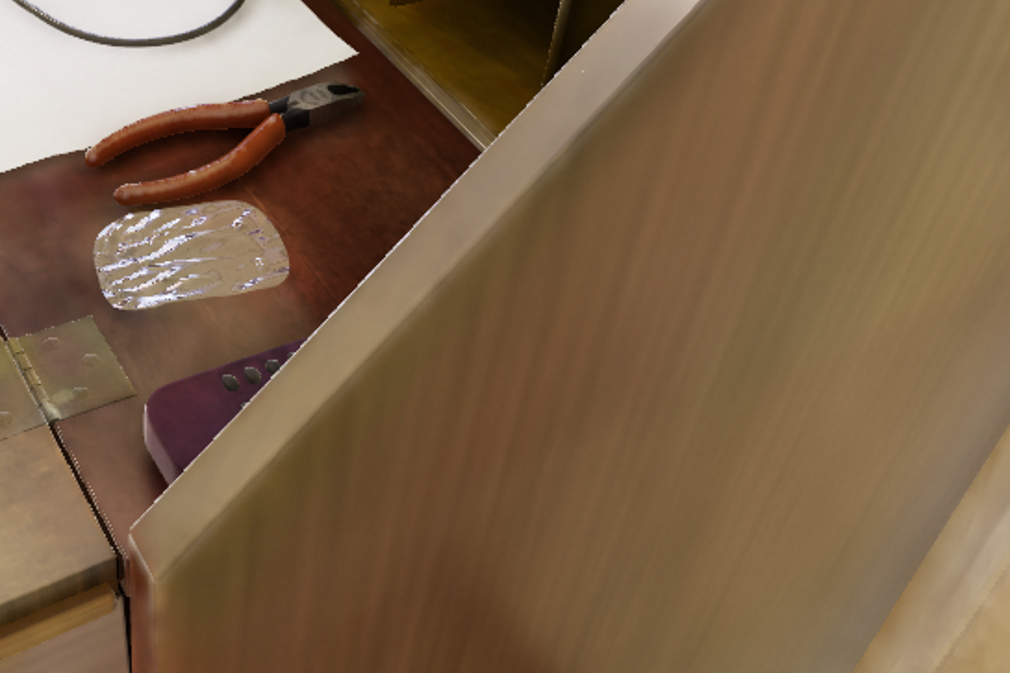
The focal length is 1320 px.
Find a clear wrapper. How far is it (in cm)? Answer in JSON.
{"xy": [132, 267], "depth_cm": 49.0}
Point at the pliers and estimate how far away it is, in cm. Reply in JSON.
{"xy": [284, 121], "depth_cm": 55.8}
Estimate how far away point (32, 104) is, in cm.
56.0
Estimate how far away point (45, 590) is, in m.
0.39
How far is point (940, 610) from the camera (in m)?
0.83
